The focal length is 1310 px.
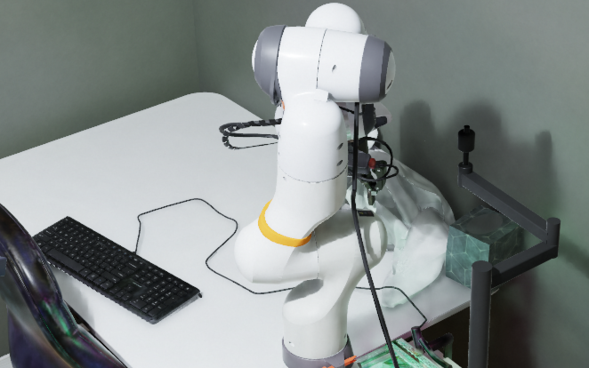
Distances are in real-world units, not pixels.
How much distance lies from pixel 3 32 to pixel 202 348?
1078 mm

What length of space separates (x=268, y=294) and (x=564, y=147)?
67.8 centimetres

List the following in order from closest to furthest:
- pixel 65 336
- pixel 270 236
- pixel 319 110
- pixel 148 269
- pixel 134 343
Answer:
pixel 319 110 < pixel 270 236 < pixel 65 336 < pixel 134 343 < pixel 148 269

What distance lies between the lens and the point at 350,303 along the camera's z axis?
8.834 ft

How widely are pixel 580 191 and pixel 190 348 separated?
2.681 feet

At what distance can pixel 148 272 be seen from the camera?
109.49 inches

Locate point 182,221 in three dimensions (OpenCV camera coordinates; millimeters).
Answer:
(-255, 86, 2989)

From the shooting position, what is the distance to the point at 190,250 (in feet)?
9.47

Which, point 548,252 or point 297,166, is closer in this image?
point 297,166

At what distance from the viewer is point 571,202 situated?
8.407ft

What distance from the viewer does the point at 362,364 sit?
2480 mm

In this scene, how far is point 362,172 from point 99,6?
116.3 centimetres

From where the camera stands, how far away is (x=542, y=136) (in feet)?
8.42

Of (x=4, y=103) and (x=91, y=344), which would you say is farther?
(x=4, y=103)

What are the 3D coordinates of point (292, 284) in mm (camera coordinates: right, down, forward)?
(-5, 211, 2760)

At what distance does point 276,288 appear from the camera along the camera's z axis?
2749 millimetres

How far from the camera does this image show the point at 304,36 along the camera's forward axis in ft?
6.50
